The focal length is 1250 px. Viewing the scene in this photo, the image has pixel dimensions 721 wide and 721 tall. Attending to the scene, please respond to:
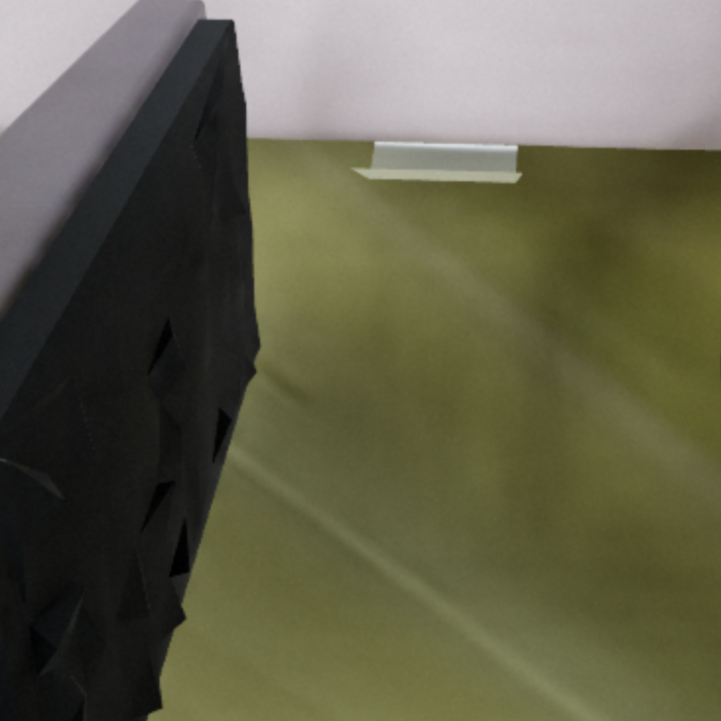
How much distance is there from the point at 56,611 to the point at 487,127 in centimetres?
7.5

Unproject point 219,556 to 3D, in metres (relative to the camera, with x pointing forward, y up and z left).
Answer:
(0.205, -0.031, 0.023)

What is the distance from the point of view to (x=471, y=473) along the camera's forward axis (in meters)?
0.195

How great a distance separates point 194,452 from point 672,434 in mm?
136

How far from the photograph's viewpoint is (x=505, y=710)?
212mm

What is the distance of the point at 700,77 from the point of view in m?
0.106

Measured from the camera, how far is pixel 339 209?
18.0 cm

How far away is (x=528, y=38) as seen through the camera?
0.346ft

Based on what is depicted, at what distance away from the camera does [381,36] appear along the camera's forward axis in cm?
10.7

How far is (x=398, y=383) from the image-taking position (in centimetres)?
19.0

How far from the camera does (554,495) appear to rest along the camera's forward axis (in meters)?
0.196

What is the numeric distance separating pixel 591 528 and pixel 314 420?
4.7cm

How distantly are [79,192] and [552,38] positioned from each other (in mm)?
63

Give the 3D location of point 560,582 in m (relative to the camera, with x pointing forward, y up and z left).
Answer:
(0.202, -0.035, -0.032)

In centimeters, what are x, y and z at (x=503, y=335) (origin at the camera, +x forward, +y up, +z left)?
(18.6, 0.4, -2.1)

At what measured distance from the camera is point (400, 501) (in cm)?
19.8

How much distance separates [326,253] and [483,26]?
80mm
